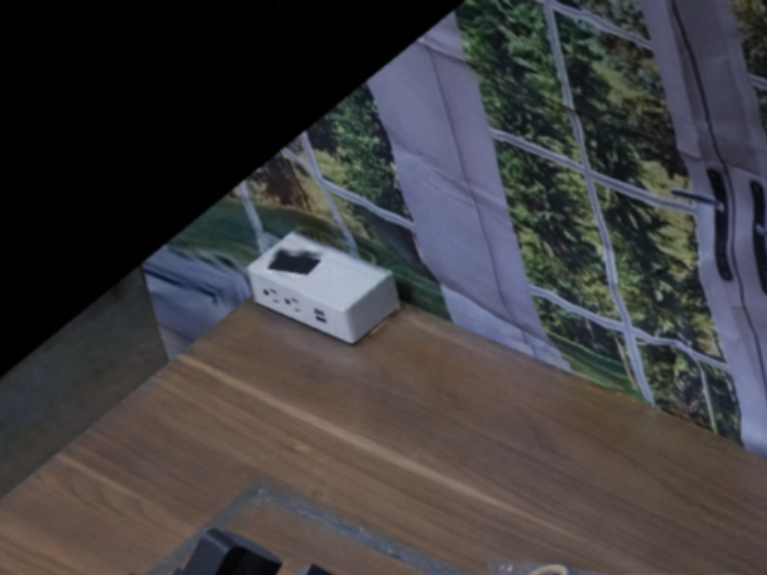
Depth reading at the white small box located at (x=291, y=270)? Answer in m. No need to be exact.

~4.4 metres

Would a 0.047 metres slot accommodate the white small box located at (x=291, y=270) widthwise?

no

